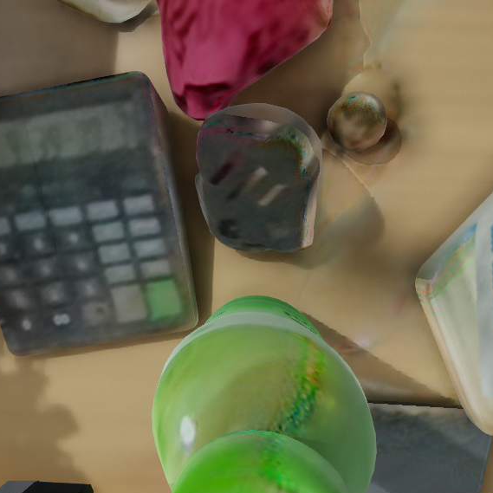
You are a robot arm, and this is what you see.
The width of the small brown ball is 4 centimetres.
